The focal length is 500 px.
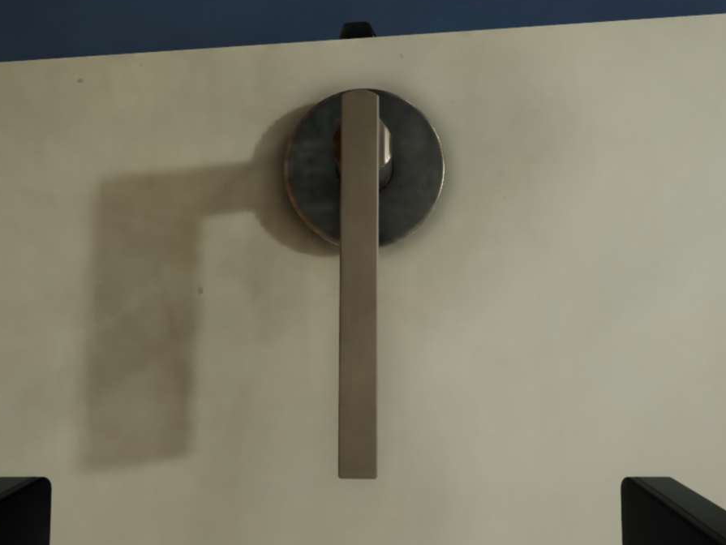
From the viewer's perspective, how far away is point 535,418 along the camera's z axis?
213 mm

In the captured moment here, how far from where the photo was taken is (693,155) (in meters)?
0.21

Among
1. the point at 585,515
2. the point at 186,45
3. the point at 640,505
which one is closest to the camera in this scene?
the point at 640,505

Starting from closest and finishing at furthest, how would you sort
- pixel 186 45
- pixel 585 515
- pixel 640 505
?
pixel 640 505 < pixel 585 515 < pixel 186 45

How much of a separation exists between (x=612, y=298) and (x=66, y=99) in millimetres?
251

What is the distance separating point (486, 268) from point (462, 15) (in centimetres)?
25.6

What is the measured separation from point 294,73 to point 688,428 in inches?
8.94

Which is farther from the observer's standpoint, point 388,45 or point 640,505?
point 388,45

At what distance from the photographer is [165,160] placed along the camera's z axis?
0.22 metres

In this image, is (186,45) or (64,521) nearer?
(64,521)

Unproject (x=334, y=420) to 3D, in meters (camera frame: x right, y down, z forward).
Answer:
(-0.012, 0.063, 0.215)

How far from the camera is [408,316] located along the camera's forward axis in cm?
21.5

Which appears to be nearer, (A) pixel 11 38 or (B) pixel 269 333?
(B) pixel 269 333

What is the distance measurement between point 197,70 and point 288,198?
69 mm

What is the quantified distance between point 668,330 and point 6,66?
0.31 meters

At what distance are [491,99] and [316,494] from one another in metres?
0.18

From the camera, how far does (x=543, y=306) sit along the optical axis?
21.4 centimetres

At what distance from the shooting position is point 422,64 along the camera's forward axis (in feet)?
0.71

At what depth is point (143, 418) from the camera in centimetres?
21.8

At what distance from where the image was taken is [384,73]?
0.715 feet

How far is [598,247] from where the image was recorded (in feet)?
0.70

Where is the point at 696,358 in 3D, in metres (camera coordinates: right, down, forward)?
(0.142, 0.037, 0.212)

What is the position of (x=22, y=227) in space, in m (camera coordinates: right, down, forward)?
(-0.146, -0.019, 0.221)
